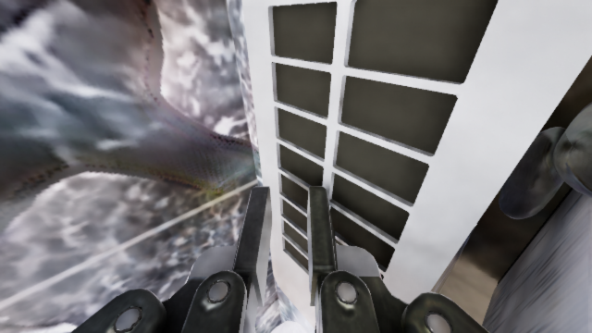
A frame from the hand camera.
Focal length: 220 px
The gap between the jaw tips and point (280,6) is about 73 millimetres.
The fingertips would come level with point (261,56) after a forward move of 28 millimetres.
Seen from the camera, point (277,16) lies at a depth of 76 millimetres.
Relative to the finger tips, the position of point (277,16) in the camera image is higher.
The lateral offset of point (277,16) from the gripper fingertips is 3 millimetres left.
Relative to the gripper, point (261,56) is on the left.
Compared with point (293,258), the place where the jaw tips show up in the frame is higher.
